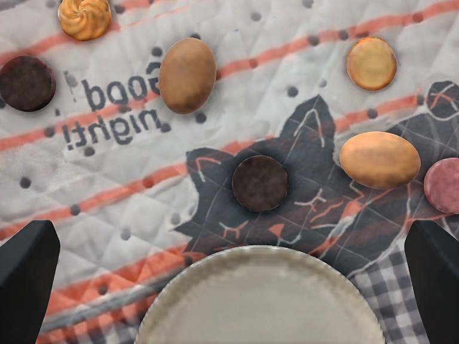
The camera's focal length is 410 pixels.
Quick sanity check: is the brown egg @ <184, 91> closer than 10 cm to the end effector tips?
no

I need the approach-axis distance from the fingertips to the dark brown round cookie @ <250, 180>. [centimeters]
17.9

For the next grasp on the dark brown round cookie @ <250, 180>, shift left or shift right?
right

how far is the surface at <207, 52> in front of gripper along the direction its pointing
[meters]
0.224

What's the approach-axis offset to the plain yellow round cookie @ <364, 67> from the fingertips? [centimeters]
23.9

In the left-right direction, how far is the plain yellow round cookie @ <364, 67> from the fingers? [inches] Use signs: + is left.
-4.3

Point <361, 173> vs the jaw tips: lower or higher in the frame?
higher

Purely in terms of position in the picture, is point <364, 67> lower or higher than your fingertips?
higher

